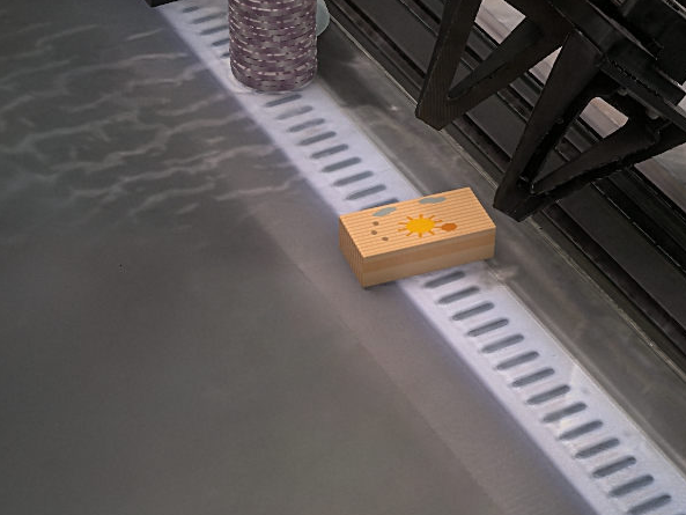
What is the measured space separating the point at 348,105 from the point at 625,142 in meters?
0.181

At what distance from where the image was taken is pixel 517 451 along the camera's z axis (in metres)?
0.743

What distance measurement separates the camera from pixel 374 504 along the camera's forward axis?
0.722 m

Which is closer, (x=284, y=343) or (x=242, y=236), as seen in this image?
(x=284, y=343)

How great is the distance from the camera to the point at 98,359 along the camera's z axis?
2.557 ft

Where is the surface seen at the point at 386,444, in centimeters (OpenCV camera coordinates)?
(1.6, 7.0, 74.5)

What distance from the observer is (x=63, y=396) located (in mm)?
763

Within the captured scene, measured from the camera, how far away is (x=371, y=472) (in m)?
0.734

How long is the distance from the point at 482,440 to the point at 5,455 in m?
0.176

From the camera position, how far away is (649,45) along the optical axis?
2.415ft

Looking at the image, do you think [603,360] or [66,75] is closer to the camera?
[603,360]

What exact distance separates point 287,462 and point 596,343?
138mm

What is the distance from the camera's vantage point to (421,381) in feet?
2.532

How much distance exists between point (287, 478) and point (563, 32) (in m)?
0.228

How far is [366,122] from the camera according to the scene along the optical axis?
35.55 inches

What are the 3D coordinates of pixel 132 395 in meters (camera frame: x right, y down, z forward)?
(-0.080, 0.052, 0.764)

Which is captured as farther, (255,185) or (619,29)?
(255,185)
